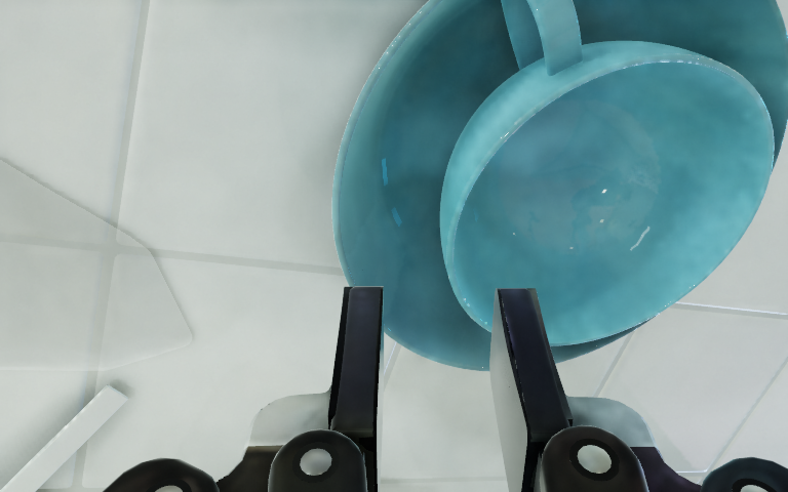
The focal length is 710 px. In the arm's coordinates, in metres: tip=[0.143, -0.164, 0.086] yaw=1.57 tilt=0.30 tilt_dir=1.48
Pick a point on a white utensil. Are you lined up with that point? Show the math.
White utensil: at (40, 463)
Spot straight below the gripper: (348, 168)
Offset right in the picture ≈ -0.108 m
Offset up in the picture ≈ -0.110 m
Picture right, in the arm's axes = (cos(yaw), sin(yaw)) = (cos(1.57), sin(1.57)) = (0.001, 1.000)
Picture up, in the arm's axes = (-sin(yaw), cos(yaw)) = (-1.000, 0.001)
Move = offset right × picture right + offset up × picture up = -0.108 × (0.001, 1.000) + (-0.110) × (-1.000, 0.001) = (0.110, -0.108) m
Goal = tip + move = (0.143, -0.164) + (0.110, -0.108) = (0.253, -0.272) m
Length of the move = √(0.110² + (-0.108)²) = 0.154 m
Lined up (within 0.02 m)? 0.154 ≥ 0.02, so no
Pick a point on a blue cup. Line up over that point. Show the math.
Blue cup: at (666, 182)
Spot straight below the gripper: (348, 168)
Offset right in the picture ≈ 0.114 m
Offset up in the picture ≈ -0.028 m
Picture right, in the arm's axes = (cos(yaw), sin(yaw)) = (cos(1.57), sin(1.57)) = (0.001, 1.000)
Picture up, in the arm's axes = (-sin(yaw), cos(yaw)) = (-1.000, 0.001)
Move = offset right × picture right + offset up × picture up = 0.114 × (0.001, 1.000) + (-0.028) × (-1.000, 0.001) = (0.028, 0.114) m
Goal = tip + move = (0.143, -0.164) + (0.028, 0.114) = (0.171, -0.050) m
Length of the move = √(0.028² + 0.114²) = 0.117 m
Already lined up (within 0.02 m)? 0.117 ≥ 0.02, so no
